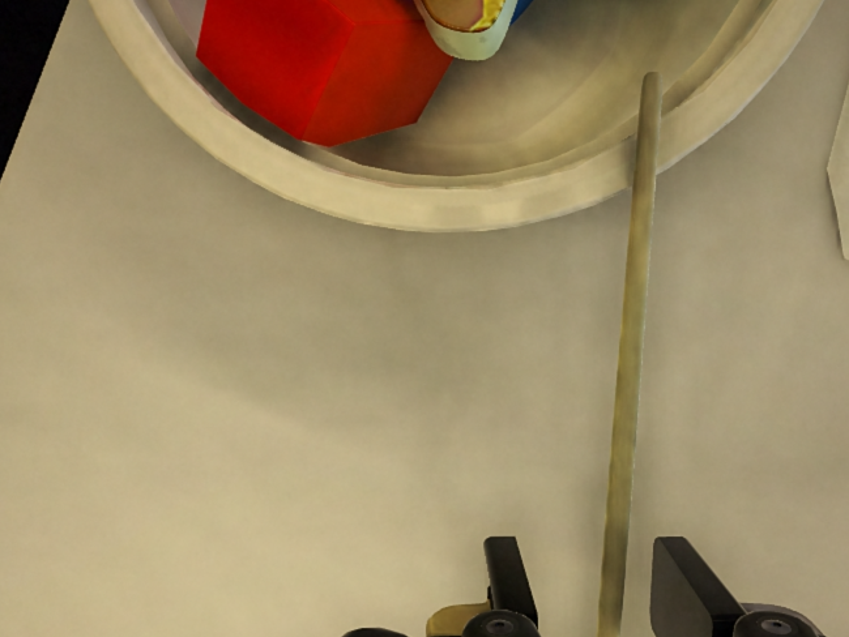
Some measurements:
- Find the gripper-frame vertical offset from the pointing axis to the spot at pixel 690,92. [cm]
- 9.8cm up
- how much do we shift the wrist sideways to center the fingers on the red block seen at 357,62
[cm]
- 4.7cm left
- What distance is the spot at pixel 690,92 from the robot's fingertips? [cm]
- ~10.0cm
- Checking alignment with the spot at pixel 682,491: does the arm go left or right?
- Right
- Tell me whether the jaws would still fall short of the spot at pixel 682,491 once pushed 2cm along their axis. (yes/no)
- Yes
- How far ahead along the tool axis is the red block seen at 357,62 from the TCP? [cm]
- ~0.7cm
